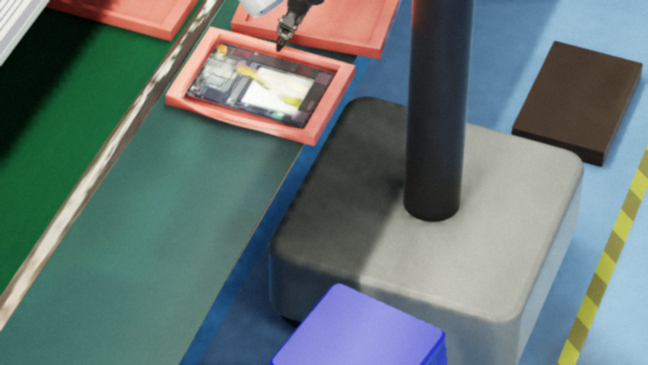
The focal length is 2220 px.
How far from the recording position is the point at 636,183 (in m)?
5.420

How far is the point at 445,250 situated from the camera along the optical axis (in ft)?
16.057

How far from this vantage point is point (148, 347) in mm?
4071

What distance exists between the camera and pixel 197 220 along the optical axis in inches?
169.25

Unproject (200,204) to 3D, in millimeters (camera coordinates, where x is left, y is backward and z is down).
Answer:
(241, -4331, 42)

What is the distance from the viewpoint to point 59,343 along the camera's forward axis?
160.51 inches

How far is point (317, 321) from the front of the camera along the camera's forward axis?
14.766ft

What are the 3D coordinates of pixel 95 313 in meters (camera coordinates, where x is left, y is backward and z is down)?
(0.425, -4.130, 0.243)

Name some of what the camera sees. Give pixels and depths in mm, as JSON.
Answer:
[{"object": "red tray", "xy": [305, 133], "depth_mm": 4433}, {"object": "flat brown box", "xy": [578, 122], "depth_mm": 5499}, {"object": "open tablet", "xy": [272, 95], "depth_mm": 4523}]

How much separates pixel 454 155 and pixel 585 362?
1.931 ft

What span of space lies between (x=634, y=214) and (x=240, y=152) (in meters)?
1.301

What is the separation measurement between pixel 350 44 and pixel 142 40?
1.452ft

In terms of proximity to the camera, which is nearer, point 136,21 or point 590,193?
point 136,21

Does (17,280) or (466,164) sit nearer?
(17,280)

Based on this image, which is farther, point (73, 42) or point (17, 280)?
point (73, 42)

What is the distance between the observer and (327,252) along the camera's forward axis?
488.8 centimetres

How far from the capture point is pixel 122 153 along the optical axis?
443.0 cm

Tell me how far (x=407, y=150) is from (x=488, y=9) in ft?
3.665
